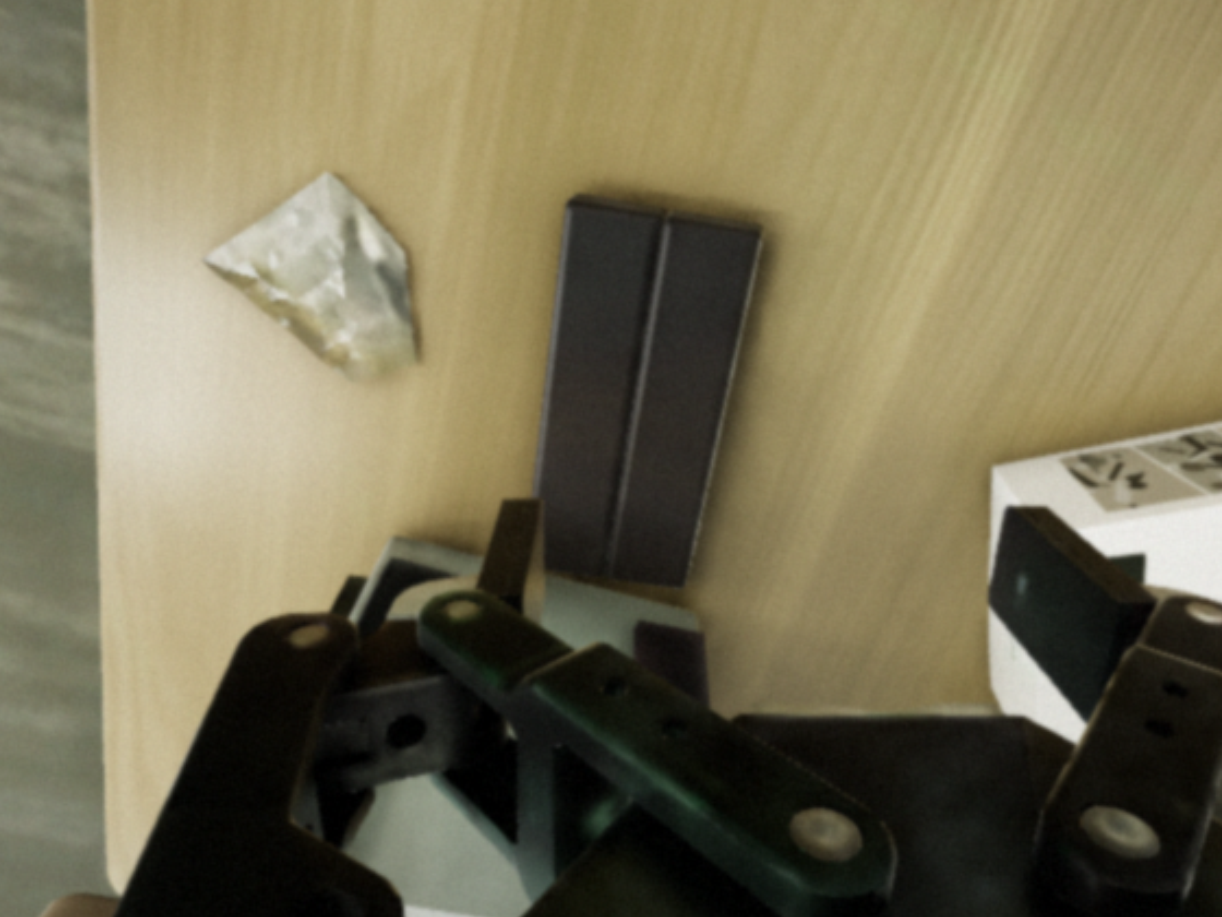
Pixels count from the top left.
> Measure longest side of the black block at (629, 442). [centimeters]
14.4 cm
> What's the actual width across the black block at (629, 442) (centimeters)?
6.6 cm
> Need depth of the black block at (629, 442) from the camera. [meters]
0.322 m
